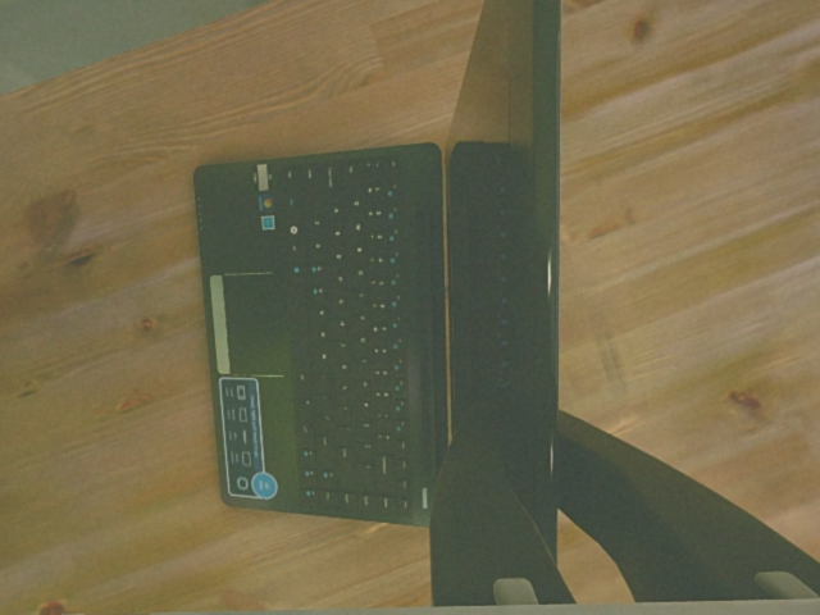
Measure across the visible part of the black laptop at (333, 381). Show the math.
Real span ≈ 29.2 cm
Edge pixels: (316, 153), (344, 518)
Span in the image = √((344 - 316)² + (518 - 153)²) = 366 px
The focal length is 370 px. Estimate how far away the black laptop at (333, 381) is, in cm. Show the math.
Distance from the camera = focal length × real span / span in the image = 370 × 29.2 / 366 = 29.5 cm
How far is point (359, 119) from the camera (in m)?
0.313
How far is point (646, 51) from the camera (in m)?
0.321
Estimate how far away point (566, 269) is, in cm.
33.6
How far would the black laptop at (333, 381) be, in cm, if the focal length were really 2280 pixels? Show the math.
Distance from the camera = focal length × real span / span in the image = 2280 × 29.2 / 366 = 181.9 cm
